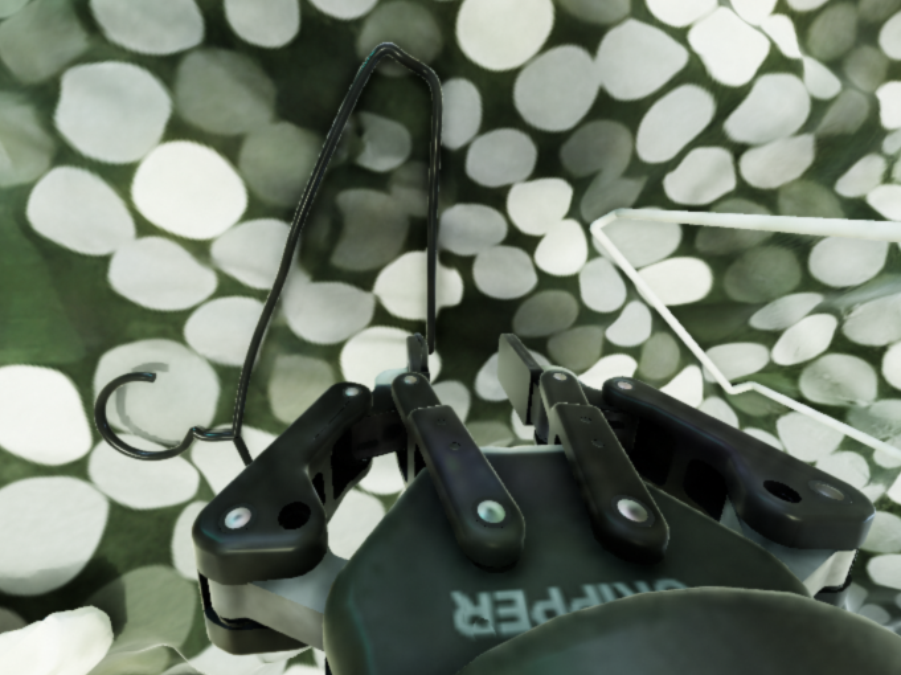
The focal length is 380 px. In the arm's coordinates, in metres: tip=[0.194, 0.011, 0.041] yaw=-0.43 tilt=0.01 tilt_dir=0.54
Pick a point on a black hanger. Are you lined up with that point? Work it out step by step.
Black hanger: pixel (412, 62)
Going straight down, the gripper lands at: (436, 300)
Gap right in the image ≈ -0.019 m
Gap up in the image ≈ 0.137 m
Image right, in the arm's axes = (cos(yaw), sin(yaw)) = (cos(-0.43), sin(-0.43)) = (0.909, -0.417)
Image up, in the arm's axes = (-sin(yaw), cos(yaw)) = (0.417, 0.909)
Move = gap right × image right + gap up × image up = -0.019 × (0.909, -0.417) + 0.137 × (0.417, 0.909) = (0.040, 0.132) m
Target = tip + move = (0.194, 0.011) + (0.040, 0.132) = (0.234, 0.143) m
Distance to move = √(0.040² + 0.132²) = 0.138 m
Lined up (within 0.02 m)? 0.138 ≥ 0.02, so no
